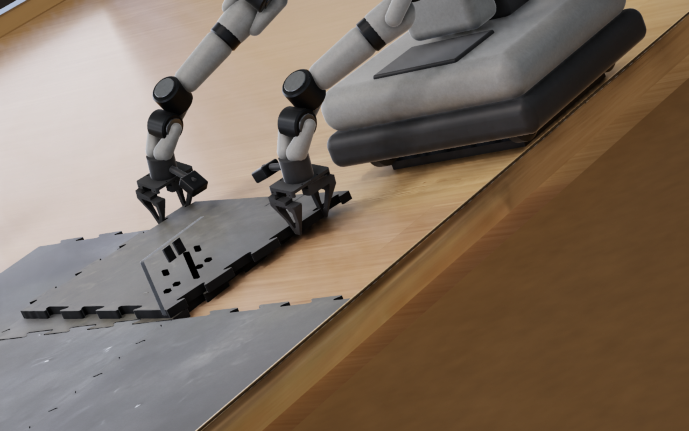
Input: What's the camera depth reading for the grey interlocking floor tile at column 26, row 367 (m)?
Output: Approx. 4.1 m.
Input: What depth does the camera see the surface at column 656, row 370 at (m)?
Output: Approx. 3.1 m.
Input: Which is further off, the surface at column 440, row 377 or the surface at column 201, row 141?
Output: The surface at column 201, row 141.
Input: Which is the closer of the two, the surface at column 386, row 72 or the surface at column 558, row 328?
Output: The surface at column 558, row 328.
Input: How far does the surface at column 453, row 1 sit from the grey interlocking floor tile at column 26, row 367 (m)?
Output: Approx. 1.1 m.
